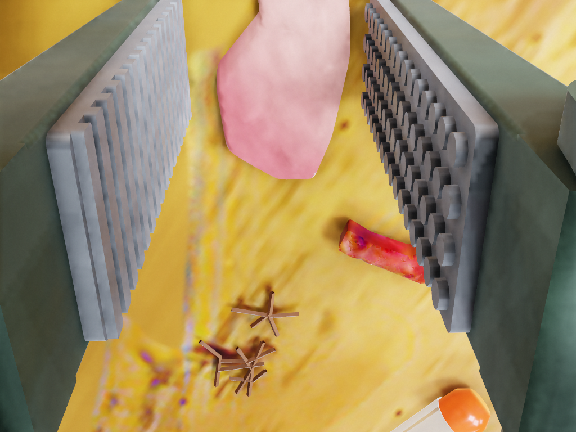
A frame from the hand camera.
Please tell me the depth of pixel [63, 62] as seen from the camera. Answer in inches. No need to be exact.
3 inches
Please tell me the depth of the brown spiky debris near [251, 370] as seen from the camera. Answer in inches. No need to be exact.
6 inches
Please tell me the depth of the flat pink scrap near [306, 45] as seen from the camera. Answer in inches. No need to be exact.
5 inches
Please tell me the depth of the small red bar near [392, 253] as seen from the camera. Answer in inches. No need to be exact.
6 inches
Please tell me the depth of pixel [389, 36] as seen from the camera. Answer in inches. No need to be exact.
4 inches
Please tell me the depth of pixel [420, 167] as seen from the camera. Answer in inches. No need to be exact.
3 inches
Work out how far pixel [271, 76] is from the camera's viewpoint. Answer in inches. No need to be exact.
5 inches
